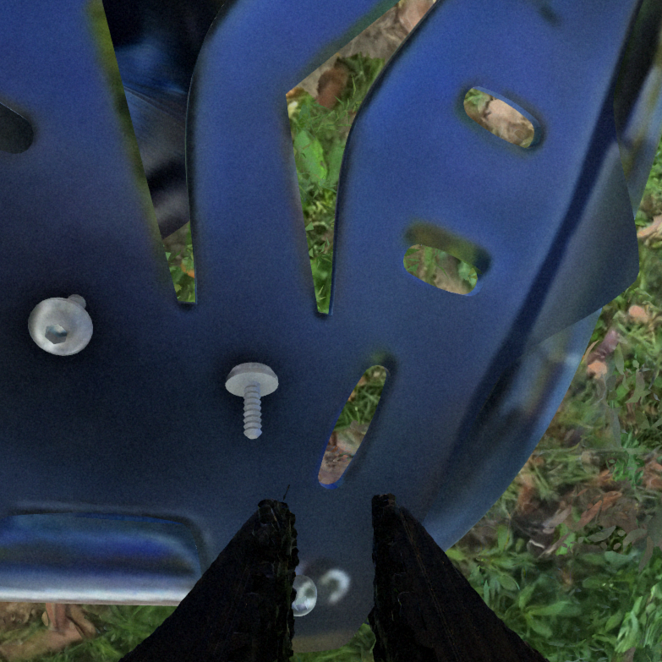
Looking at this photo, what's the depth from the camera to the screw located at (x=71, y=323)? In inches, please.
4.8
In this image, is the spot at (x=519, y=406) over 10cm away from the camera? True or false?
true
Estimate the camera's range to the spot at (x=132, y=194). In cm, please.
13.8
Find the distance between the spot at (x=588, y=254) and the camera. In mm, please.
175
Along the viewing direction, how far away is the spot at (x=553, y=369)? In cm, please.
17.8
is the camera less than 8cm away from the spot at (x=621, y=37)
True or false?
false
